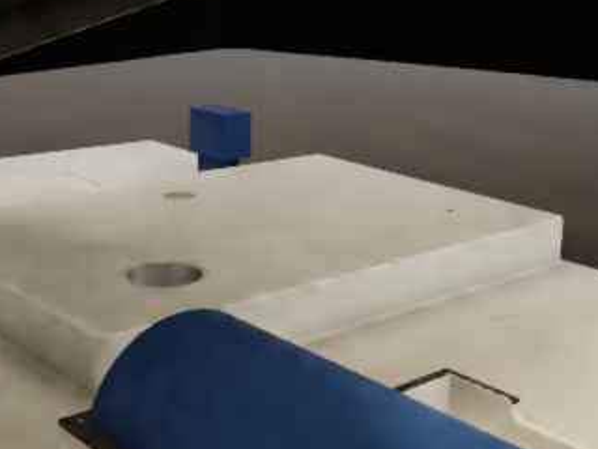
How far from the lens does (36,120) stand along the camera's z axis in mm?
529

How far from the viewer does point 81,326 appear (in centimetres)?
20.3

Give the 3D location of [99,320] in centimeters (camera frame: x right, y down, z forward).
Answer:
(-3.9, 1.9, 20.6)

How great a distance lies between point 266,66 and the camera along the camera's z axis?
777mm

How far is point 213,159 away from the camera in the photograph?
37.5cm

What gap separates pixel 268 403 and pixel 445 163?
33.4 centimetres

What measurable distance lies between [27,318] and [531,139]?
35.0 cm

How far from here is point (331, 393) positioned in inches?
5.10

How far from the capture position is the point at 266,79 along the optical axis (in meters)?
0.706

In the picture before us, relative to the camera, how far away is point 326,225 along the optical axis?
27.7 cm

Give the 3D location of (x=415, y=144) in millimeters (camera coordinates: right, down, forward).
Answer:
(56, -38, 494)

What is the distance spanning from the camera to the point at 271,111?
1.896 ft

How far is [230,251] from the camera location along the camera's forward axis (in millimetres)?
252

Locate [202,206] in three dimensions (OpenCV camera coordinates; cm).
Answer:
(-2.7, -0.5, 29.2)
